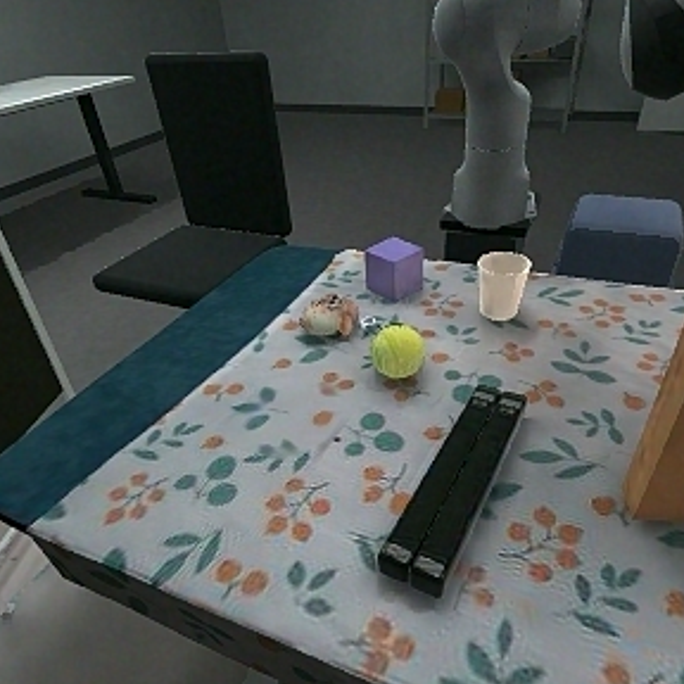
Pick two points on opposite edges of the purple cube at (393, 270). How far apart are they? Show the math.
Physical size ≈ 10.9 cm
Edge pixels: (393, 237), (393, 301)
Apparent size = 301 − 237 = 64 px
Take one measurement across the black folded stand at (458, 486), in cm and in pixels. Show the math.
Physical size ≈ 6.1 cm
Edge pixels: (427, 472), (486, 499)
Apparent size = √((486 − 427)² + (499 − 472)²) = 65 px
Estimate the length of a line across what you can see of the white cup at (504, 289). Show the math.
Physical size ≈ 10.5 cm
Edge pixels: (504, 251), (504, 320)
Apparent size = 320 − 251 = 69 px
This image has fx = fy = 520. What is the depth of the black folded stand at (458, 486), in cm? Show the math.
Distance = focal length × physical size ÷ apparent size = 520 × 6.1 ÷ 65 = 48.8 cm
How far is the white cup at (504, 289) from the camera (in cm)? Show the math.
Distance = focal length × physical size ÷ apparent size = 520 × 10.5 ÷ 69 = 79.1 cm
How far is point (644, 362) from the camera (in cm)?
67.5
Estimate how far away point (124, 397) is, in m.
0.684
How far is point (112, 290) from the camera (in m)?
1.531
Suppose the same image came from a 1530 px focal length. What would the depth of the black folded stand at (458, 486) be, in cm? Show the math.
Distance = focal length × physical size ÷ apparent size = 1530 × 6.1 ÷ 65 = 143.6 cm
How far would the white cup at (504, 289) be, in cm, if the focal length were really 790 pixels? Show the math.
Distance = focal length × physical size ÷ apparent size = 790 × 10.5 ÷ 69 = 120.2 cm
